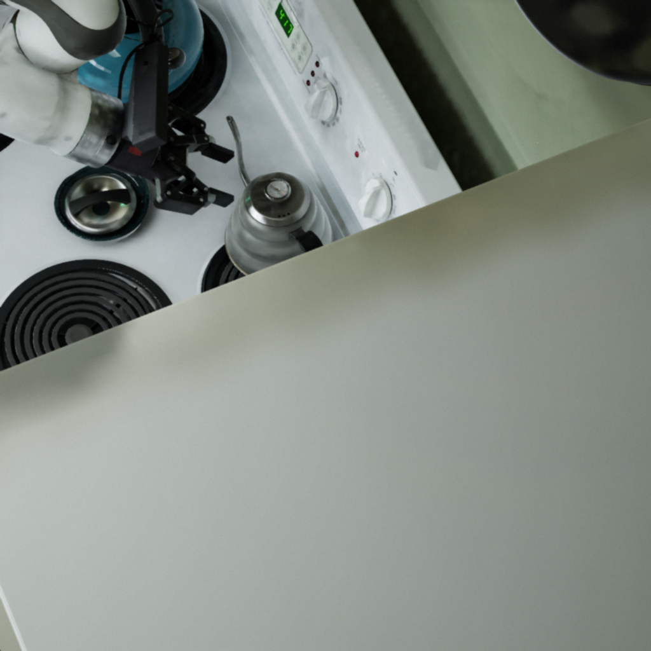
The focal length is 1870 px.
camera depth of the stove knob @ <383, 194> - 2.28 metres
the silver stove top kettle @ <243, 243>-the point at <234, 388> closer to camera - The point at <234, 388>
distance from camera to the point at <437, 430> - 1.50 metres
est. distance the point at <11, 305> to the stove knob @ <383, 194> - 0.51 metres
